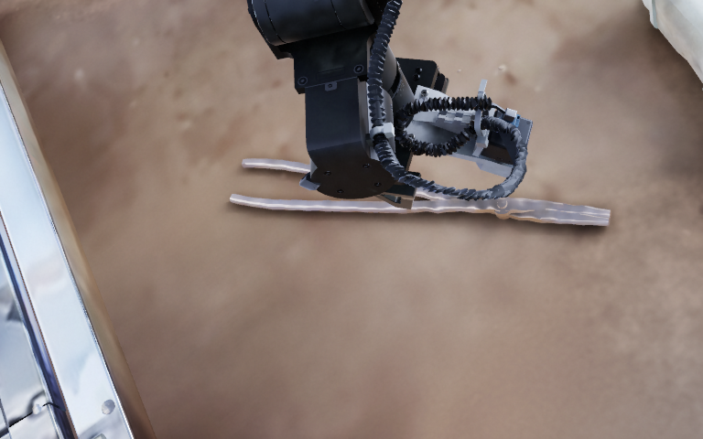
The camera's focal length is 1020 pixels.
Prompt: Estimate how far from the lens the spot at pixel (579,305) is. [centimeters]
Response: Approx. 82.8 cm.

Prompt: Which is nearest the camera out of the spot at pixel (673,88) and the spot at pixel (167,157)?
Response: The spot at pixel (673,88).

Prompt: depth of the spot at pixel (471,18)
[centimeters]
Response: Approx. 98.4 cm.

